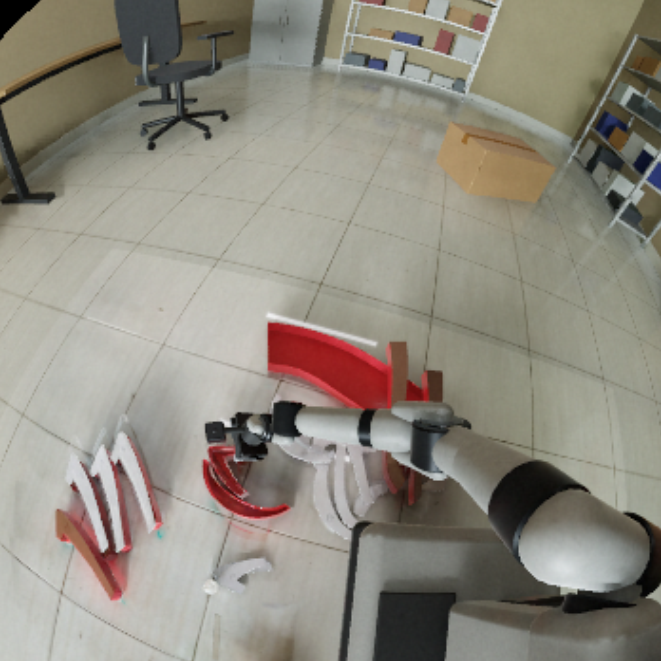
[request] Depth of the white crescent template at pixel (318,491) from the viewer?
[a] 76 cm [b] 126 cm
[reply] [a] 76 cm
[request] Is the curved red letter shell at pixel (238,509) at a shallower depth than the surface at (424,432)?
[a] No [b] Yes
[reply] [a] No
[request] Need the closer of the large red letter at pixel (325,361) and the surface at (61,270) to the camera.
[a] the surface at (61,270) [b] the large red letter at pixel (325,361)
[reply] [b] the large red letter at pixel (325,361)
[request] Do you think the surface at (169,261) or the surface at (226,386) is closer to the camera?
[a] the surface at (226,386) [b] the surface at (169,261)
[reply] [a] the surface at (226,386)
[request] How far does the surface at (377,325) lie from the point of view of this shot?
[a] 431 cm [b] 857 cm [c] 217 cm [d] 109 cm
[reply] [d] 109 cm
[request] How far is the curved red letter shell at pixel (238,509) away from the surface at (424,432)?
[a] 93 cm [b] 54 cm
[reply] [b] 54 cm
[request] Find the depth of the surface at (211,270).
[a] 118 cm [b] 254 cm
[reply] [a] 118 cm
[request] I'd like the distance from the camera to the surface at (346,519).
[a] 35 cm [b] 73 cm
[reply] [b] 73 cm
